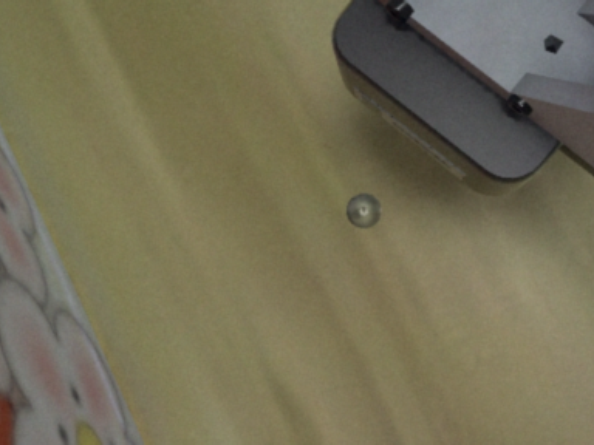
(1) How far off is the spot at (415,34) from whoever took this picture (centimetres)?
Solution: about 15.0 cm
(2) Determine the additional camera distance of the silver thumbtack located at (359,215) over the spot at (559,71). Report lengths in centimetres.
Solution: about 12.8 cm
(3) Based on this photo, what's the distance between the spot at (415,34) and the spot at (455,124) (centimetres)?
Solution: about 1.6 cm
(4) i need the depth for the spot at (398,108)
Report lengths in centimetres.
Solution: about 15.0 cm
